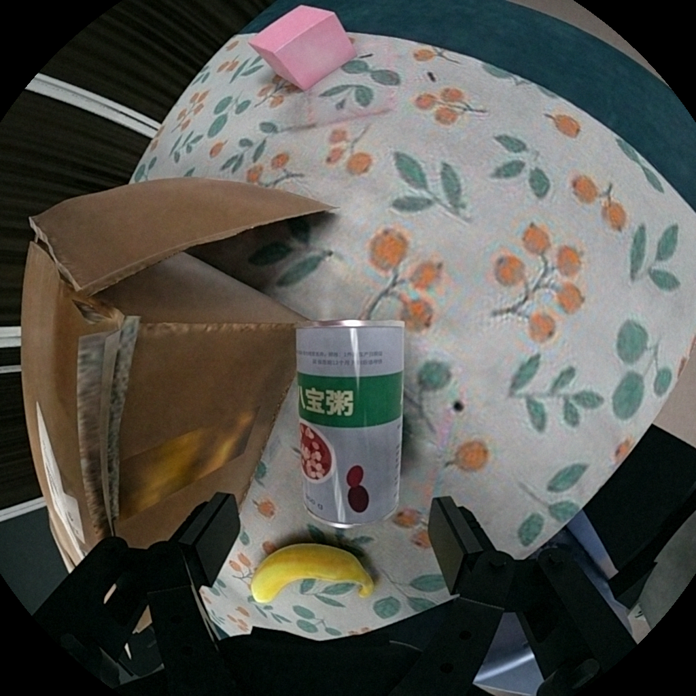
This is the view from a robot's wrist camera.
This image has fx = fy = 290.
1. Which is the far one, the pink cube block @ (307, 51) or the brown cardboard box @ (113, 315)? Format: JSON
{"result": "pink cube block"}
2. What distance separates the yellow banana @ (291, 568) from the spot at pixel (460, 546) (centimetres)? Format: JSON
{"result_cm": 20.6}
3. Compared to the spot at pixel (460, 546), how much farther from the lens is the yellow banana @ (291, 568) (centimetres)? Format: JSON
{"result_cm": 13.0}
4. Length of the straight line joining the pink cube block @ (307, 51) and the brown cardboard box @ (113, 315) (centimetres)? Format: JSON
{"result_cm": 27.4}
